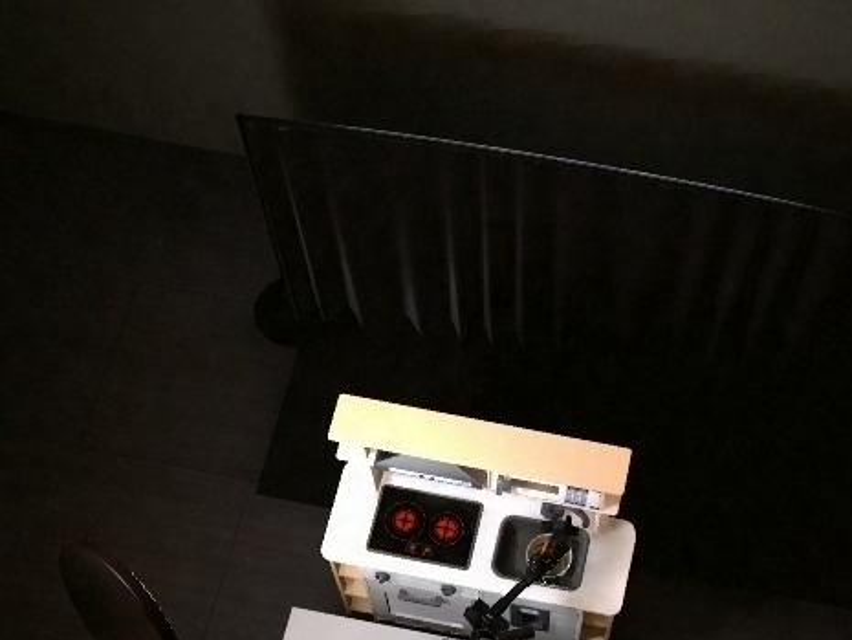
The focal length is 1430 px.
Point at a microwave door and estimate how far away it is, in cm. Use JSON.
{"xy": [526, 485], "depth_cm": 350.7}
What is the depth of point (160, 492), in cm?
437.3
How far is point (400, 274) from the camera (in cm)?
440.7
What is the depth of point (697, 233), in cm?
389.7
